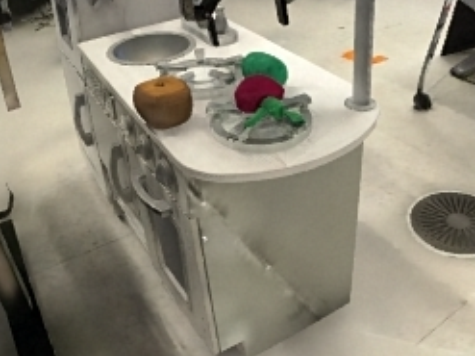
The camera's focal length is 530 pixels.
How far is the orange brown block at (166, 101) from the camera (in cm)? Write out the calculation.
True size ≈ 7.6 cm
Opposite edges: (136, 111), (192, 93)
Apparent size = sqrt((192 - 136)^2 + (111 - 93)^2) = 59 px
Depth = focal length * true size / apparent size = 530 * 7.6 / 59 = 68.3 cm
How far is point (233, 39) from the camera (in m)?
0.930
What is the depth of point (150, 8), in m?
1.017
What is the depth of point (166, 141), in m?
0.639
